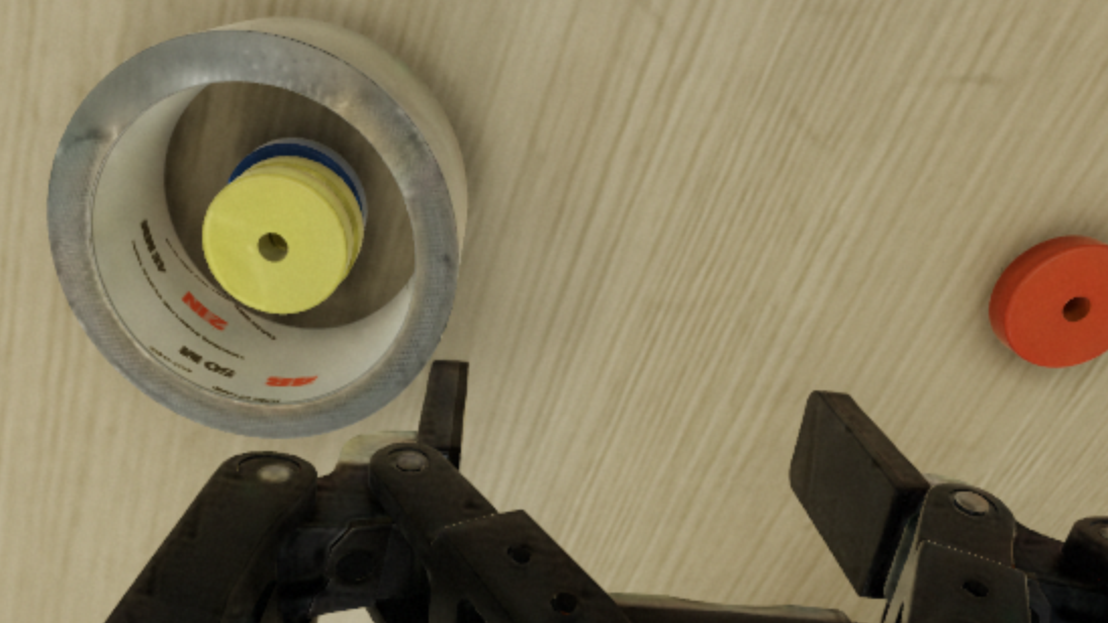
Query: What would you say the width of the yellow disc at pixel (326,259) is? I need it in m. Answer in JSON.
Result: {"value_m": 0.036}
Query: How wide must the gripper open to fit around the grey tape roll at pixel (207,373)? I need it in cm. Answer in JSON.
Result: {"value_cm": 9.3}
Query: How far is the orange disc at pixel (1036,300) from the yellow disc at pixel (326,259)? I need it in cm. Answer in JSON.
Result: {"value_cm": 19.2}
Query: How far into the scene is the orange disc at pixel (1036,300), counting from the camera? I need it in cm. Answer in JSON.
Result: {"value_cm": 22.9}
